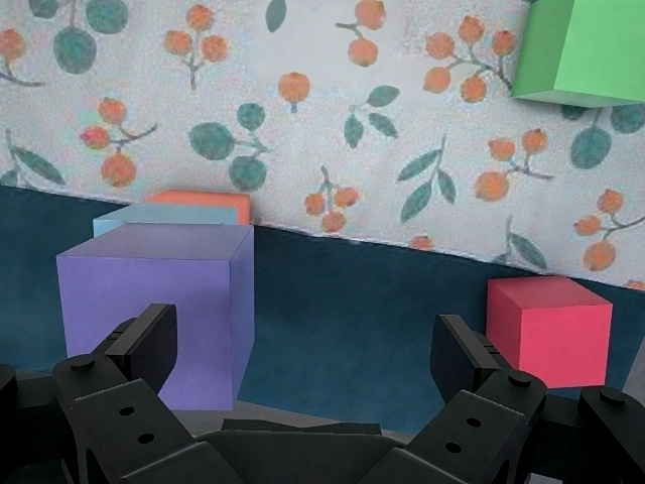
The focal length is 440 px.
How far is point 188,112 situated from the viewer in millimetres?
369

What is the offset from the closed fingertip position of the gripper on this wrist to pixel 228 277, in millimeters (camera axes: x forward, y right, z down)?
(30, -33, -15)

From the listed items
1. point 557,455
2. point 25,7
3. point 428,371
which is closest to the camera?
point 557,455

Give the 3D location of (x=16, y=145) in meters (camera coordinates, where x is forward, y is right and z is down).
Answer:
(0.373, -0.257, -0.081)

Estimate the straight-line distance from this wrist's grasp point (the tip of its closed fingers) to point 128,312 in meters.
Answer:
0.083

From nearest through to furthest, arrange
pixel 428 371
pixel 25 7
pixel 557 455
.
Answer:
pixel 557 455, pixel 25 7, pixel 428 371

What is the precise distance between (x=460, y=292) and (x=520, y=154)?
0.133 meters

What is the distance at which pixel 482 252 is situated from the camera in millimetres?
402

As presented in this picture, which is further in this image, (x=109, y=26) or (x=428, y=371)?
(x=428, y=371)

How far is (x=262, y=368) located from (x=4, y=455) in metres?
0.342

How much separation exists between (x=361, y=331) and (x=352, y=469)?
34.9 cm

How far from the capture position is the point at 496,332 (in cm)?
39.5

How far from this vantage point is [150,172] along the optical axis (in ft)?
1.248

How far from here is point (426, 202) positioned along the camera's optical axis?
39.0 cm

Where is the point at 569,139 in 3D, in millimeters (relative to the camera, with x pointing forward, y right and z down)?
(379, 211, -87)

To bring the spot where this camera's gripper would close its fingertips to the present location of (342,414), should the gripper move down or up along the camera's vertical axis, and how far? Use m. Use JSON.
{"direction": "down", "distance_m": 0.142}

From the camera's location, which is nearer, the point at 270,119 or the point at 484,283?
the point at 270,119

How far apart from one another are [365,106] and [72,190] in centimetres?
26.1

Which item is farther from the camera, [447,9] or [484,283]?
[484,283]

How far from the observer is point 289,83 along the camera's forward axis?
1.196ft

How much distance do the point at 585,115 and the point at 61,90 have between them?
17.12 inches

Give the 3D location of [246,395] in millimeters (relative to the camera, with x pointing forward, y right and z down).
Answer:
(434, -74, 150)

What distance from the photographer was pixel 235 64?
1.183 ft

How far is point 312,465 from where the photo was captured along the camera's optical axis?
7.6 cm

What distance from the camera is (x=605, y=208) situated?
1.292ft

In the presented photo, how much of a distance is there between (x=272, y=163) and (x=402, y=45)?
14.3 centimetres

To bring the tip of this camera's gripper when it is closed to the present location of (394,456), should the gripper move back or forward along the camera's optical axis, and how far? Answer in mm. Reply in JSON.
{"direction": "back", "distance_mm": 87}
